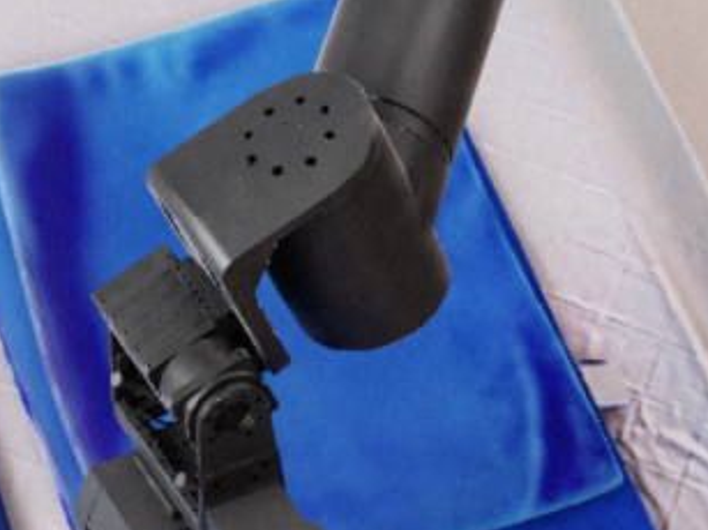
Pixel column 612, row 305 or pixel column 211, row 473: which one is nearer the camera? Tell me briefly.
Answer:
Pixel column 211, row 473 is closer to the camera.
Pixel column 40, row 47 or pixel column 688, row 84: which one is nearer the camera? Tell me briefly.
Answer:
Pixel column 40, row 47 is closer to the camera.
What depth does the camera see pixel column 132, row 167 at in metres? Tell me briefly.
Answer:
The depth is 1.73m.
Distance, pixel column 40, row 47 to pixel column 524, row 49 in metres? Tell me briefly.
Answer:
I get 0.28m.
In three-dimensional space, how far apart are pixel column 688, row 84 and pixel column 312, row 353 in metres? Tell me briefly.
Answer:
About 1.06m.
